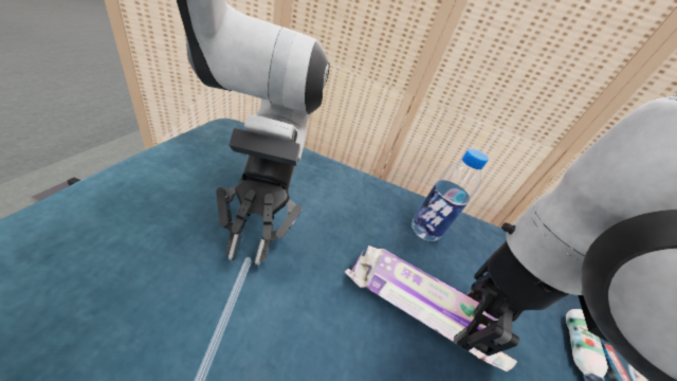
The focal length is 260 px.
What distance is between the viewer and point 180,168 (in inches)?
21.34

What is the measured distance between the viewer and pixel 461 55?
0.79m

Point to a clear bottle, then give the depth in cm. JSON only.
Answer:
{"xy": [437, 216], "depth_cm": 50.7}

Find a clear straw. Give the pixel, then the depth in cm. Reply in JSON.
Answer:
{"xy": [199, 377], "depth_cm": 28.8}

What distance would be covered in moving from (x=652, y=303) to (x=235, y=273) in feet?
1.37

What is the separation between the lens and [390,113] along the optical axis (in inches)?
37.21

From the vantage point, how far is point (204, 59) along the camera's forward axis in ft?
1.03

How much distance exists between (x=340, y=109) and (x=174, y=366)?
870 millimetres

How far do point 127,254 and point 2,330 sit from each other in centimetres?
12.7

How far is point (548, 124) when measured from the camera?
819mm

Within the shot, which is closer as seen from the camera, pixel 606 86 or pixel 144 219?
pixel 144 219

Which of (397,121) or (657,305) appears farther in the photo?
(397,121)

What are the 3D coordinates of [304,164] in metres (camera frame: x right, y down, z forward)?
(-0.086, -0.065, 0.660)

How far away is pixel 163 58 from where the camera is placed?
0.88m

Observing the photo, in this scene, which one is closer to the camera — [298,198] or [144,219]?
[144,219]

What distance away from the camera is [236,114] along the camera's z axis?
104.3 cm

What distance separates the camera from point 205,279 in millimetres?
381

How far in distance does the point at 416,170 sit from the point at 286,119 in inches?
29.47

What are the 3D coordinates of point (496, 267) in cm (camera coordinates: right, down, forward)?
(18.2, 8.8, 30.2)
